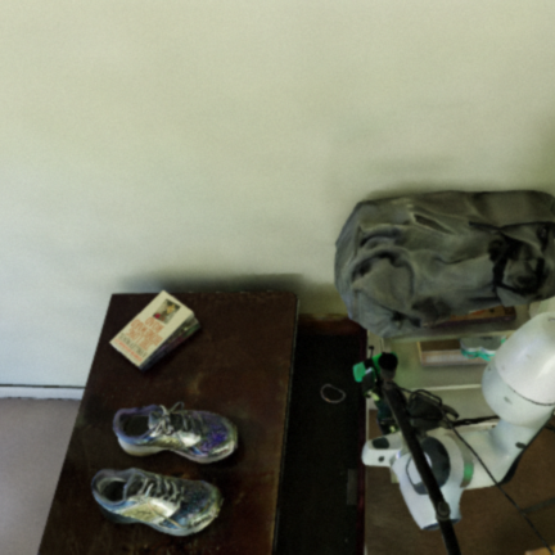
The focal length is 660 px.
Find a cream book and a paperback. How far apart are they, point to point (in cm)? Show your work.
Cream book: pixel (149, 335), depth ≈ 154.6 cm
Paperback: pixel (193, 323), depth ≈ 156.4 cm
Offset across the image ≈ 10.5 cm
Depth offset = 156.4 - 154.6 = 1.8 cm
Distance = sqrt(offset across the image^2 + depth offset^2) = sqrt(10.5^2 + 1.8^2) = 10.7 cm
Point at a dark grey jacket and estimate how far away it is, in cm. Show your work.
Position in the image: (405, 283)
Edges: (444, 190), (461, 315)
Size in the image = sqrt((461 - 444)^2 + (315 - 190)^2) = 126 px
Physical size ≈ 25.6 cm
Depth = focal length * physical size / size in the image = 660 * 25.6 / 126 = 134.1 cm
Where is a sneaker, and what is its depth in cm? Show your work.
Position in the image: (168, 431)
Edges: (113, 424), (237, 436)
Size in the image = sqrt((237 - 113)^2 + (436 - 424)^2) = 125 px
Physical size ≈ 25.8 cm
Depth = focal length * physical size / size in the image = 660 * 25.8 / 125 = 136.2 cm
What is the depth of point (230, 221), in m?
1.506
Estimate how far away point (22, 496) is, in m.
2.272
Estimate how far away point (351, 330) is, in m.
1.622
